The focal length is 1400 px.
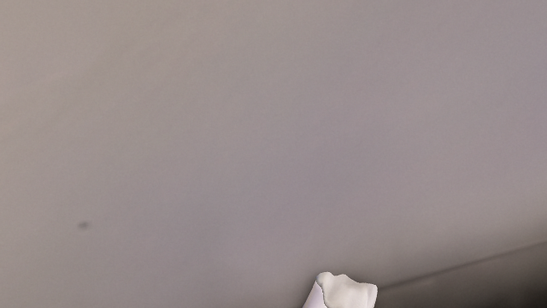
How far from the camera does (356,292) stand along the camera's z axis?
0.857m

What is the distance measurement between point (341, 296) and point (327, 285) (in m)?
0.011

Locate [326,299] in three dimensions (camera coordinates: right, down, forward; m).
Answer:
(0.032, 0.088, 0.851)

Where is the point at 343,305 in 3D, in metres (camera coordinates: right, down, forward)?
(0.042, 0.092, 0.852)

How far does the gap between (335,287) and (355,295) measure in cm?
1.4

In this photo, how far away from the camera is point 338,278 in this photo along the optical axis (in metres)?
0.856

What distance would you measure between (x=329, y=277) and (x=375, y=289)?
34mm

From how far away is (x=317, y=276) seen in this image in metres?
0.851

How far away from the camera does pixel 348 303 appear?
0.854 m

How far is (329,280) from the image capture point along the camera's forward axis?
853 mm

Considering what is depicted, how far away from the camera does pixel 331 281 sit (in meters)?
0.854

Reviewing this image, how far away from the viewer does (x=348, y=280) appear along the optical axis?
0.859 metres

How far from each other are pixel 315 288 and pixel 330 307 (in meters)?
0.014

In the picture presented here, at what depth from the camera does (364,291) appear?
861mm

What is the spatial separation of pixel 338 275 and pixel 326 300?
17 millimetres

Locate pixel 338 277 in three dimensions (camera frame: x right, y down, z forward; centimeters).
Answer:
(3.9, 7.5, 85.6)

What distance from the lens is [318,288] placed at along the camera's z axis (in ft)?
2.789

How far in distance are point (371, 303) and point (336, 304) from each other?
2.9cm
